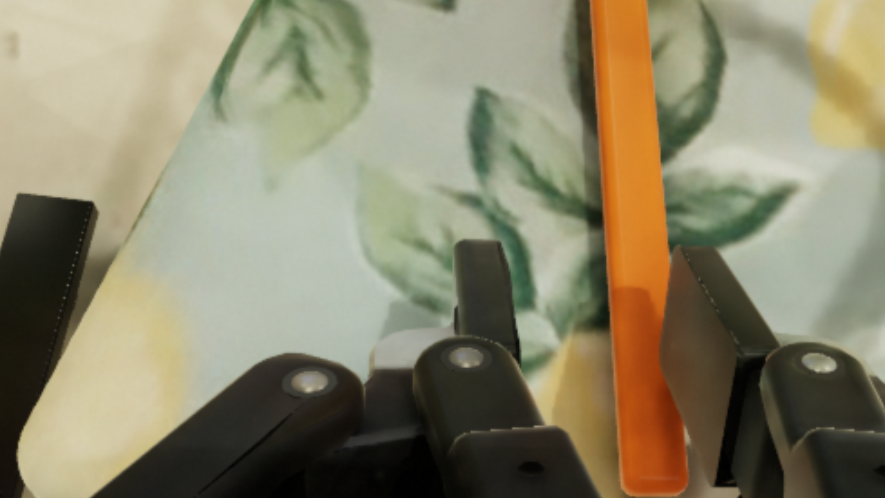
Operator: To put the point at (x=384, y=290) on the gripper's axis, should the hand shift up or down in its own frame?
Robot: down
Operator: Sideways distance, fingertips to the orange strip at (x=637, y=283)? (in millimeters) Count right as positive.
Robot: 13
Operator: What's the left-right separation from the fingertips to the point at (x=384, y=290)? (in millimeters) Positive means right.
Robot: -32
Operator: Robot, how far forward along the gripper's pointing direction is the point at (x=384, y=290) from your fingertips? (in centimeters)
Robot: 2.6
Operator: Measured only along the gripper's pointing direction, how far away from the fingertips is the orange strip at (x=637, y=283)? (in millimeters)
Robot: 16
